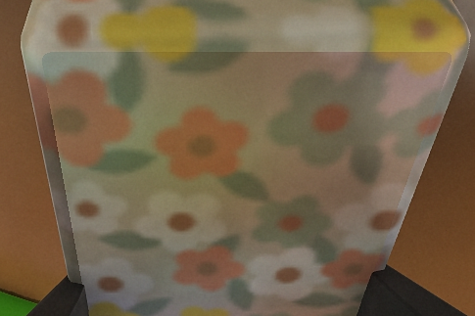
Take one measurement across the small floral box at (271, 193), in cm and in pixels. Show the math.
Real size ≈ 5.2 cm
Edge pixels: (51, 193), (414, 193)
Size in the image = 414 - 51 = 363 px
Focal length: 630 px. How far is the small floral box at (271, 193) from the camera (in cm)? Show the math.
Distance = focal length · real size / size in the image = 630 · 5.2 / 363 = 9.0 cm
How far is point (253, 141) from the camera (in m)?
0.082
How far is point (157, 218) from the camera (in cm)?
9.3
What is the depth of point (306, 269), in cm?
10.2
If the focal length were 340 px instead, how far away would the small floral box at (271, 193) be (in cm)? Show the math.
Distance = focal length · real size / size in the image = 340 · 5.2 / 363 = 4.9 cm
